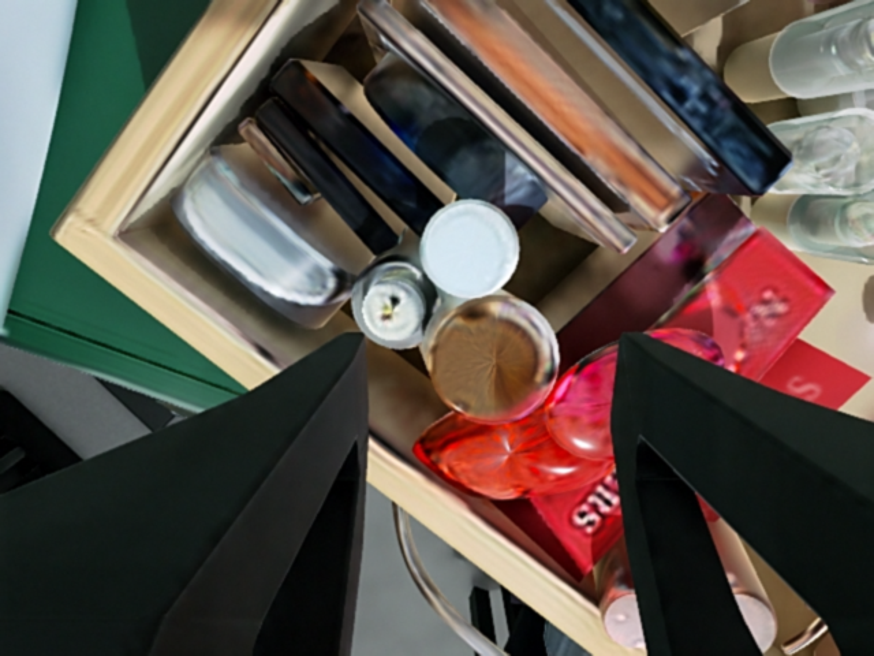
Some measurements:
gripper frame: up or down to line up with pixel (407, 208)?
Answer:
down
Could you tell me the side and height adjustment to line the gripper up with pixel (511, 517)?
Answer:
right 0.9cm, down 7.0cm
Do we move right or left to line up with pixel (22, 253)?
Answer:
left
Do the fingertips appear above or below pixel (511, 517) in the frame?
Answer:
above
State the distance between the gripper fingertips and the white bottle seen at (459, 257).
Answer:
roughly 4.8cm
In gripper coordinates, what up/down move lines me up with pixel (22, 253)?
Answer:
down 5.1cm
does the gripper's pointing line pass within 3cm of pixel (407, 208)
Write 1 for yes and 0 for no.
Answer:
1
